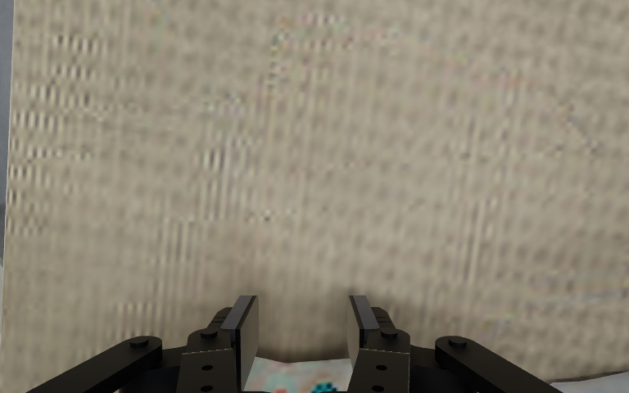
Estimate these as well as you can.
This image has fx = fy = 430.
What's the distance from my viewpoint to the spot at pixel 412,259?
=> It's about 186 mm away.
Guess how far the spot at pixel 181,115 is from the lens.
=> The camera is 180 mm from the spot at pixel 181,115.
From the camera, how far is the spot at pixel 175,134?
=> The spot at pixel 175,134 sits about 181 mm away.
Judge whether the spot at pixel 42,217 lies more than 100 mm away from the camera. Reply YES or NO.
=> YES
